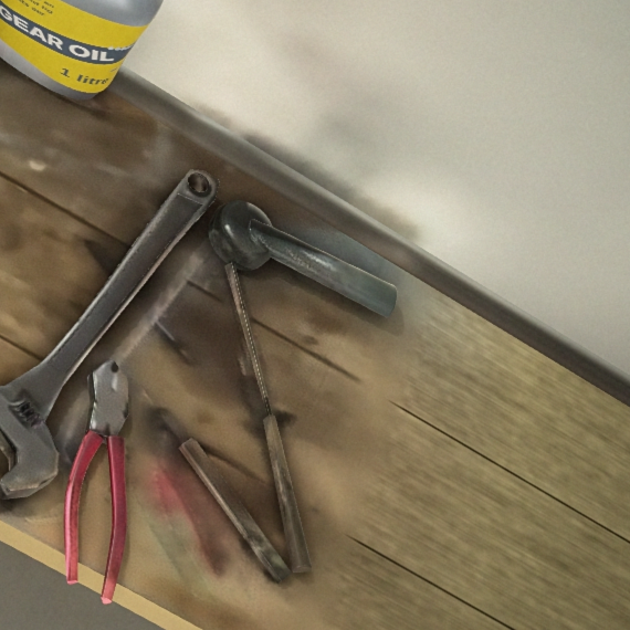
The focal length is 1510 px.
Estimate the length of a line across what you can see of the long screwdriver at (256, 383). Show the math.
Physical size ≈ 28.4 cm
Endpoints: (228, 264), (302, 572)
Size in pixels = sqrt((302 - 228)^2 + (572 - 264)^2) = 317 px
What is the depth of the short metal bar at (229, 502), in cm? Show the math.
Physical size ≈ 13.6 cm
Endpoints: (185, 442), (285, 578)
Size in pixels = sqrt((285 - 185)^2 + (578 - 442)^2) = 169 px
Distance from the camera = focal length * physical size / size in pixels = 1510 * 13.6 / 169 = 121.5 cm
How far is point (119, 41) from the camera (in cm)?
128.8
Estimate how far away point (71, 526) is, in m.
1.15
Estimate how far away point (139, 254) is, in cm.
128.6
